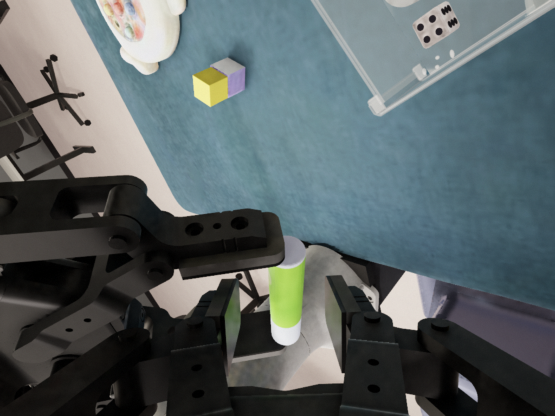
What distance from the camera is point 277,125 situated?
54.6 cm

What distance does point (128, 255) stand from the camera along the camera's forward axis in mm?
139

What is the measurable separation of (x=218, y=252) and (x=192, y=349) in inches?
1.67

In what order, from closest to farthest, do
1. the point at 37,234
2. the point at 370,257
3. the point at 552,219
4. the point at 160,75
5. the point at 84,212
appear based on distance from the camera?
the point at 37,234
the point at 84,212
the point at 552,219
the point at 370,257
the point at 160,75

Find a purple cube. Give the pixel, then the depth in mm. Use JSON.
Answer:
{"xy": [227, 65], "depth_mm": 521}

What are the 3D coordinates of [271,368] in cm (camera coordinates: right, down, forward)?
(-0.9, 22.3, 50.1)

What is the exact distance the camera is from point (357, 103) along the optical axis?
42.8 centimetres

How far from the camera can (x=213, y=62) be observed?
563mm

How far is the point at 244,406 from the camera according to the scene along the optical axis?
0.253ft

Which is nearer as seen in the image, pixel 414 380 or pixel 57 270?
pixel 414 380

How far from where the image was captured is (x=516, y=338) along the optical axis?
0.572 metres

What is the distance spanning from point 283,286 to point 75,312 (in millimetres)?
73

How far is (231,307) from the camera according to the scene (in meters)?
0.134

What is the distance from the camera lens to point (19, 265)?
13.1 cm

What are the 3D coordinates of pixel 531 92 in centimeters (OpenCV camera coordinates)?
(21.5, -9.8, 30.6)

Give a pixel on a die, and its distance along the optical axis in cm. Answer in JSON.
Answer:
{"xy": [440, 18], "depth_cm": 18.7}

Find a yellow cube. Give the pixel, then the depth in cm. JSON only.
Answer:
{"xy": [207, 89], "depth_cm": 49.4}

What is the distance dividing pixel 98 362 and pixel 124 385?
1.3cm

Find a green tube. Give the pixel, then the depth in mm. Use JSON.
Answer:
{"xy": [281, 308], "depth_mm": 153}

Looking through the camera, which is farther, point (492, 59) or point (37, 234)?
point (492, 59)
